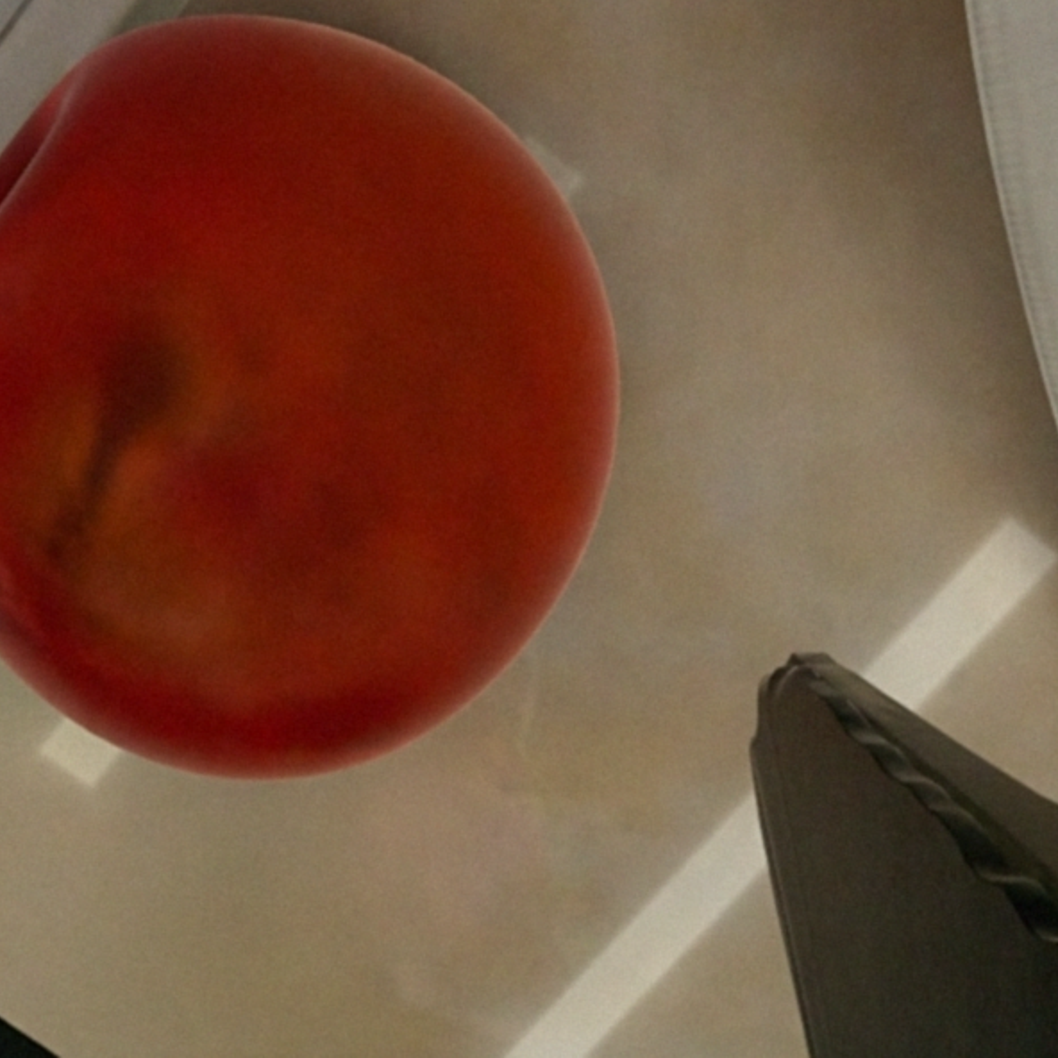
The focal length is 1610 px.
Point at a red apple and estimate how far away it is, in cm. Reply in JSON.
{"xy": [245, 458], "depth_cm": 13.7}
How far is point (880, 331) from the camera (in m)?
0.210
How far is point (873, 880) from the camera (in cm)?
11.7
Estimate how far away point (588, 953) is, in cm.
23.5
